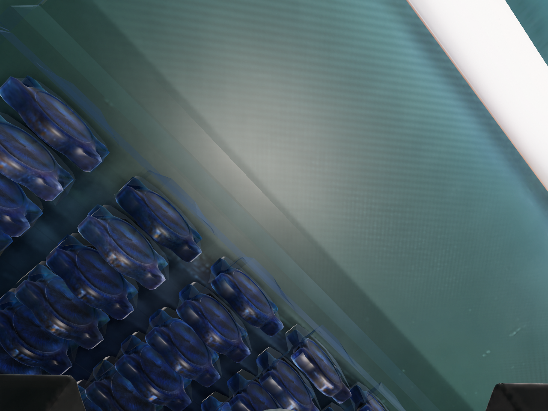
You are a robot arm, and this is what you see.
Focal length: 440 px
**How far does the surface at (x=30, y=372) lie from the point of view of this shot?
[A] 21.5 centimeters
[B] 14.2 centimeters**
[A] 21.5 centimeters

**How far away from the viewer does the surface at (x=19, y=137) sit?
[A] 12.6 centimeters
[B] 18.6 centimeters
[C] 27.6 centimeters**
[B] 18.6 centimeters

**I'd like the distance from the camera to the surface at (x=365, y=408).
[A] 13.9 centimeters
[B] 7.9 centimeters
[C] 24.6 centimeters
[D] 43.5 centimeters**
[C] 24.6 centimeters

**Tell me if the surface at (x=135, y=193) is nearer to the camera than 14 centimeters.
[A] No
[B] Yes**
[A] No

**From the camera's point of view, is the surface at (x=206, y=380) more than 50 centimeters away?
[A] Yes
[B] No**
[B] No

